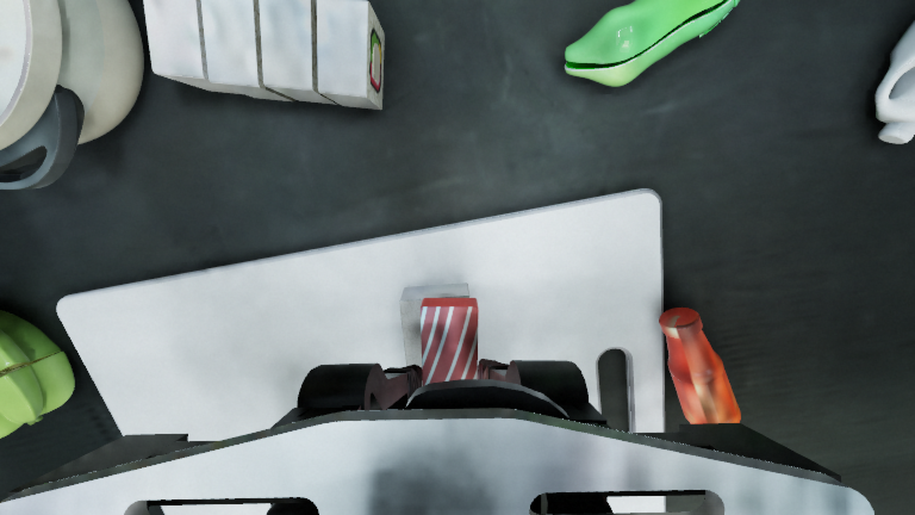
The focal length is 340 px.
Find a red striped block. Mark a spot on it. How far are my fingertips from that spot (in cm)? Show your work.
Where the fingertips would meet: pixel (450, 375), depth ≈ 17.5 cm
Red striped block: pixel (453, 324), depth ≈ 15.4 cm
Forward = object depth − fingertip depth = 15.4 − 17.5 = -2.1 cm
Right of the fingertips ≈ 0.2 cm
Down from the fingertips ≈ -3.0 cm
Straight-line distance = √(forward² + right² + down²) = √((-2.1)² + 0.2² + (-3.0)²) = 3.7 cm
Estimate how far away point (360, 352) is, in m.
0.214
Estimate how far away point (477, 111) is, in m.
0.185
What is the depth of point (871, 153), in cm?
19.7
